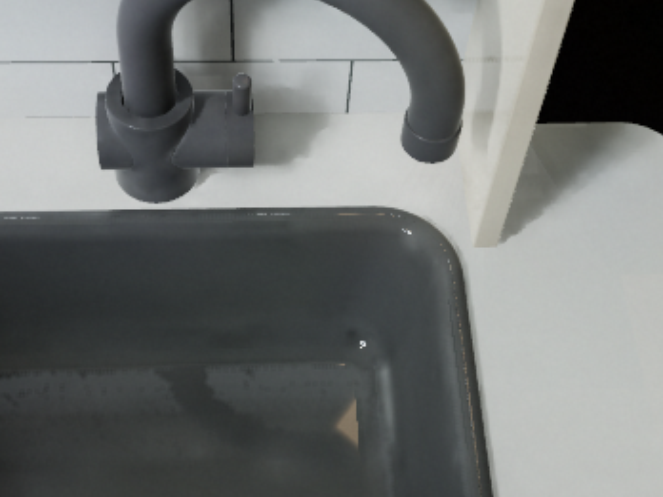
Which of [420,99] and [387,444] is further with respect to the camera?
[387,444]

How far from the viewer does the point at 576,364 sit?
449mm

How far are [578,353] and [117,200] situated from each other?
0.196m

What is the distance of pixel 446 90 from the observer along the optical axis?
0.394 metres

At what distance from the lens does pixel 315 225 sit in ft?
1.558

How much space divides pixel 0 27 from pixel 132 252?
102mm

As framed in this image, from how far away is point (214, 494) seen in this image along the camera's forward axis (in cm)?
47.6

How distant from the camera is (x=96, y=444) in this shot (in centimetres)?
48.5

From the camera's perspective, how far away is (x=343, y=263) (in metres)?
0.489

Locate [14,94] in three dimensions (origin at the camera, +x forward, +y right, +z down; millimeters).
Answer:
(489, -133, -65)

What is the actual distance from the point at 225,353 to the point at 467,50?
0.545 feet

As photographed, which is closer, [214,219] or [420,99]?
[420,99]

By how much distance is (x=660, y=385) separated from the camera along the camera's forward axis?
0.445 m

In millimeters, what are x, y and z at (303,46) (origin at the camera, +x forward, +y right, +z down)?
(475, -11, -82)

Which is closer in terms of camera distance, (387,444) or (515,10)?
(515,10)

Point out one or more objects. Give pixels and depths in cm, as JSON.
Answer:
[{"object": "tap lever", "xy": [242, 96], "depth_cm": 44.4}, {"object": "faucet", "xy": [153, 151], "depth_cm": 45.2}, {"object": "tap spout", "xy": [159, 4], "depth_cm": 39.2}]

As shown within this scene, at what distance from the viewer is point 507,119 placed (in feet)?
1.344

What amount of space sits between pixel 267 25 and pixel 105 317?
0.143 meters
